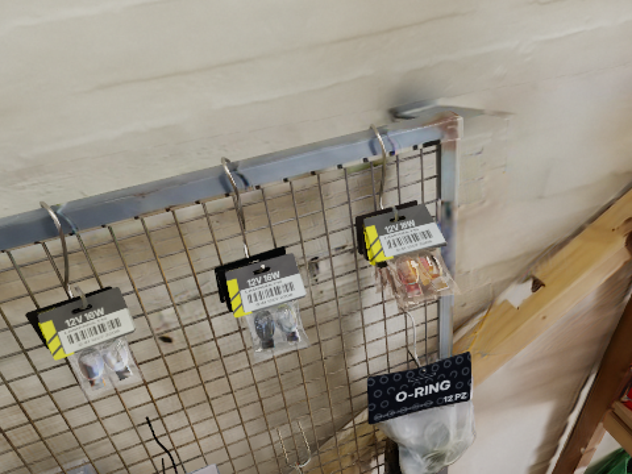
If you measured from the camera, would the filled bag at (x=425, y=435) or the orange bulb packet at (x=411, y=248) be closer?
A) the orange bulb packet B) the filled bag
A) the orange bulb packet
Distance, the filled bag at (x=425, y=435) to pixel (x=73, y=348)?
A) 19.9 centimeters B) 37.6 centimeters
B) 37.6 centimeters
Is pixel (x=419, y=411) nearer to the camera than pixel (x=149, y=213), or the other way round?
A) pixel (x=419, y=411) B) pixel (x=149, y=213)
B) pixel (x=149, y=213)
